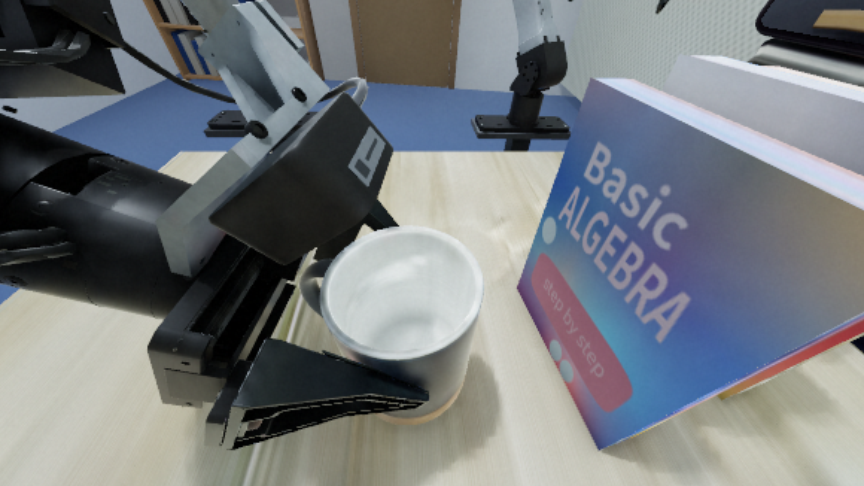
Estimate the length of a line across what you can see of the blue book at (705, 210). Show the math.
Actual size: about 14.2 cm
Edges: (642, 83), (782, 361)
Apparent size = sqrt((782 - 642)^2 + (361 - 83)^2) = 311 px
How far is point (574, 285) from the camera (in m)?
0.213
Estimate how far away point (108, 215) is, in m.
0.097
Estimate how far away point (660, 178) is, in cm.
13.7
